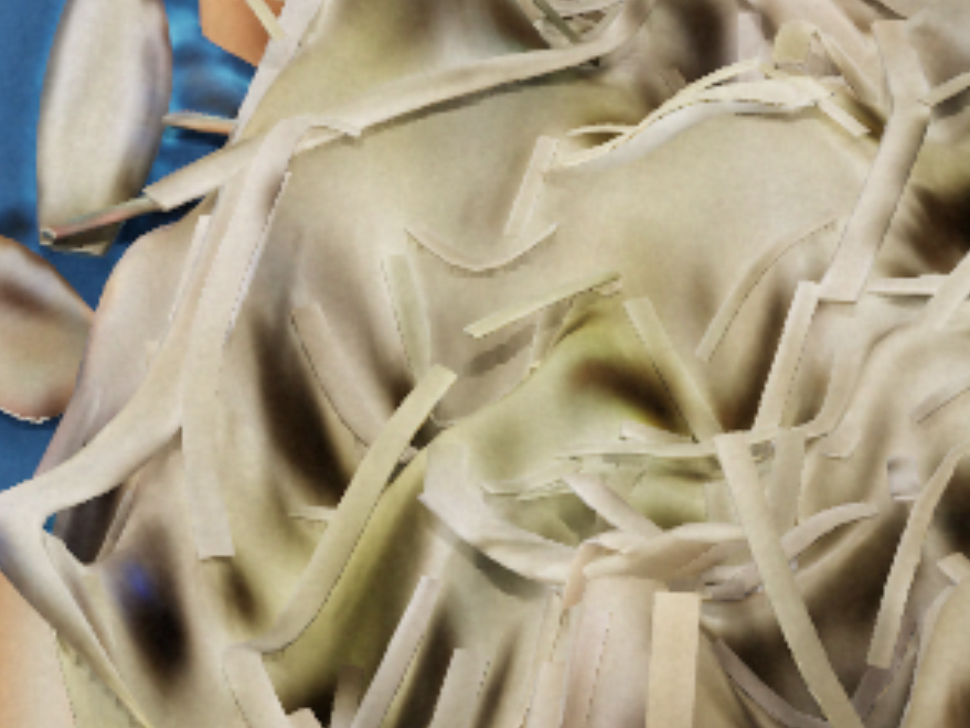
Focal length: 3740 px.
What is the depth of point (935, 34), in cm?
47.1
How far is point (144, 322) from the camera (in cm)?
44.8
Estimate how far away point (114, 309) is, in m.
0.45
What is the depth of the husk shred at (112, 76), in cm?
50.5
